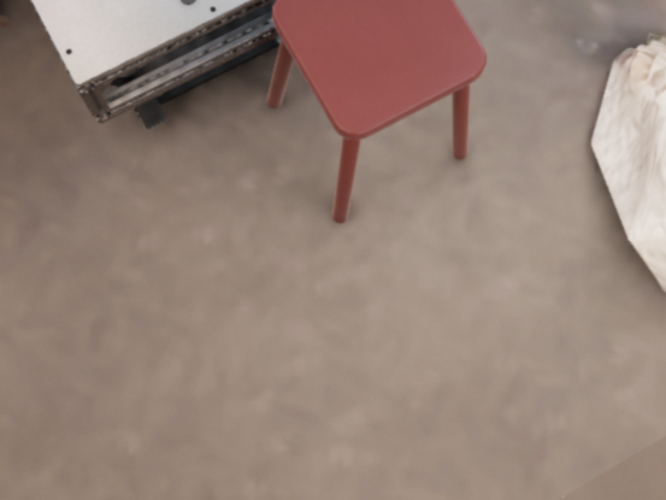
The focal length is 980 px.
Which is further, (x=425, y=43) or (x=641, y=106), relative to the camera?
(x=641, y=106)

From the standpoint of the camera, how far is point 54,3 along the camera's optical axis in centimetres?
163.0

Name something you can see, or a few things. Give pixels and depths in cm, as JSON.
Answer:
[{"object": "red stool", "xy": [353, 63], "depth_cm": 159.3}]

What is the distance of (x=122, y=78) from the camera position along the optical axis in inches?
69.89

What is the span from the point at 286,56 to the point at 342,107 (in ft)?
0.786

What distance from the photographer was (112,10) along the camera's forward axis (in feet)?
5.341

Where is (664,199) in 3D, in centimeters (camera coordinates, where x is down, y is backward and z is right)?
(-9.4, -183.0, 61.6)

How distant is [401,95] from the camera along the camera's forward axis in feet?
5.188

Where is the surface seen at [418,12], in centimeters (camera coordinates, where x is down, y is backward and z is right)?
(-38.9, -161.7, 14.0)

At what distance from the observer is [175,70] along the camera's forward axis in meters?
1.748

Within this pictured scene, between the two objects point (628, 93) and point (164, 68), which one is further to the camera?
point (628, 93)

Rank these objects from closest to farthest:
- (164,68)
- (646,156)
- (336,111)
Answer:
1. (336,111)
2. (164,68)
3. (646,156)

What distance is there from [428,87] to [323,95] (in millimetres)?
169

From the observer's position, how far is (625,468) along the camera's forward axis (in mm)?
1864

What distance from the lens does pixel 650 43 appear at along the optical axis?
2.009 m

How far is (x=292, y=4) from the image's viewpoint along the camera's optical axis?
1.617m

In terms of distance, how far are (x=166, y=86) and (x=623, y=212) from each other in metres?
0.894

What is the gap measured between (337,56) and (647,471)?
3.209ft
